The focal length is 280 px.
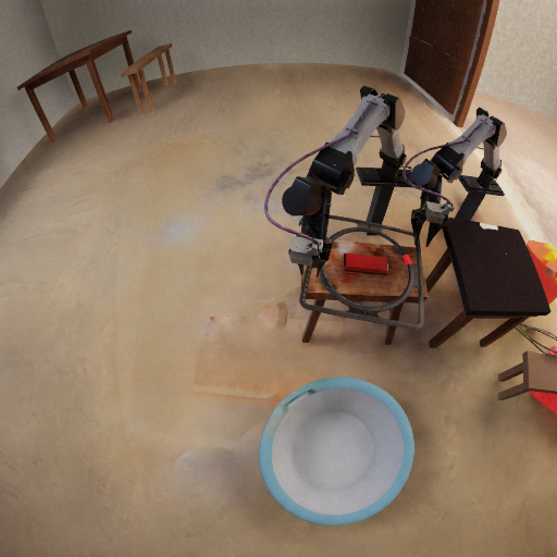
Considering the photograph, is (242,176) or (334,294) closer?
(334,294)

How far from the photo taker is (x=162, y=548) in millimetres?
542

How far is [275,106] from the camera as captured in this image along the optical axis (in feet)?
6.418

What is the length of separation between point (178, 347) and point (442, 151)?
103.5 cm

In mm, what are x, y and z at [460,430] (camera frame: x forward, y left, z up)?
(729, -620, -516)

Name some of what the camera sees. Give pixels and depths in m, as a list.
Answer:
- red mobile phone (354, 259): 0.725 m

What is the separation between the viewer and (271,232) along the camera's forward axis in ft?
3.983

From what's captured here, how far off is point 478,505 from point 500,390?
0.441 m

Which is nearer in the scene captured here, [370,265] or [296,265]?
[370,265]

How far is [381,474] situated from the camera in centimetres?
63.3

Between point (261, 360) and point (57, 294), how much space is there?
3.398 feet

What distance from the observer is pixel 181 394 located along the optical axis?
843mm

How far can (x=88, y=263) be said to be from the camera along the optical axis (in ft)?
3.800

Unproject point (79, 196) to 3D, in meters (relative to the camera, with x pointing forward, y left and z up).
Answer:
(1.468, 1.284, 0.531)

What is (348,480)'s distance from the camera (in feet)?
2.224

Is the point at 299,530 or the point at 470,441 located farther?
the point at 470,441

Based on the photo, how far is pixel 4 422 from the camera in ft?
2.326

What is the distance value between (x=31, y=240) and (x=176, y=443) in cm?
153.7
